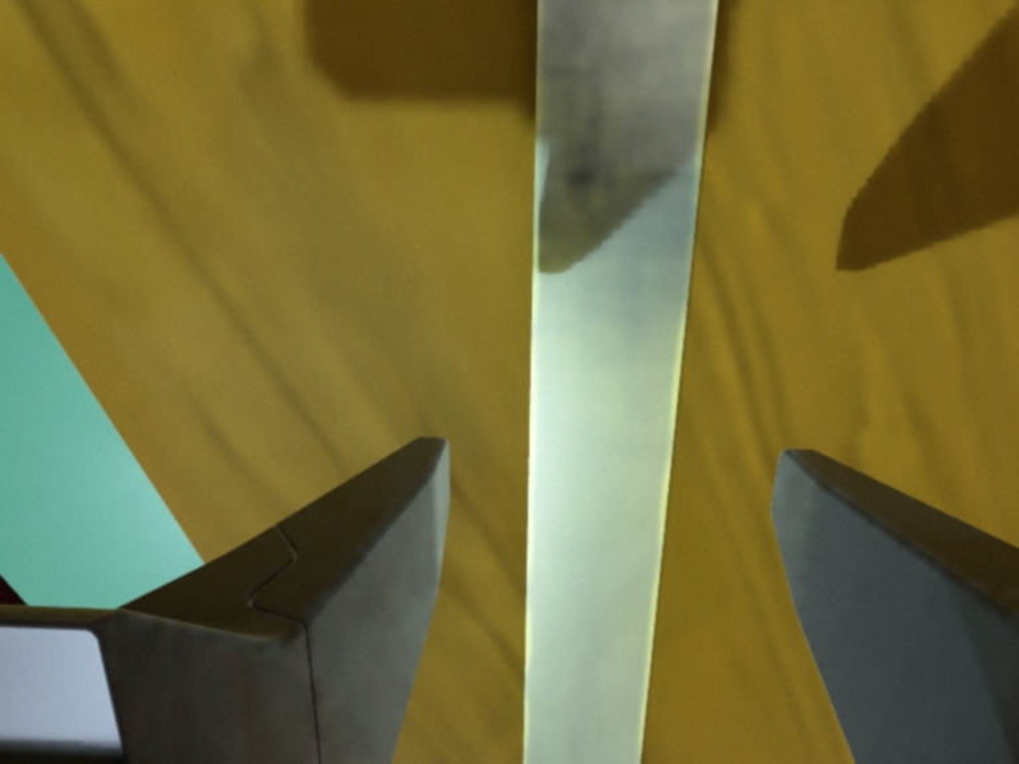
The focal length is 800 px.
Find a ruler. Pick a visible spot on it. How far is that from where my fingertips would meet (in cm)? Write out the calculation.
Where the fingertips would meet: pixel (610, 479), depth: about 11.0 cm
Ruler: pixel (583, 348), depth: about 14.0 cm
Ahead = object depth - fingertip depth = 14.0 - 11.0 = 3.0 cm
Right of the fingertips: about -0.1 cm
Down from the fingertips: about -1.9 cm
Distance = sqrt(ahead^2 + right^2 + down^2) = sqrt(3.0^2 + (-0.1)^2 + (-1.9)^2) = 3.6 cm
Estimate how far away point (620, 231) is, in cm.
13.1
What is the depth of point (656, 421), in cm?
14.5
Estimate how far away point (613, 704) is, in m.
0.17
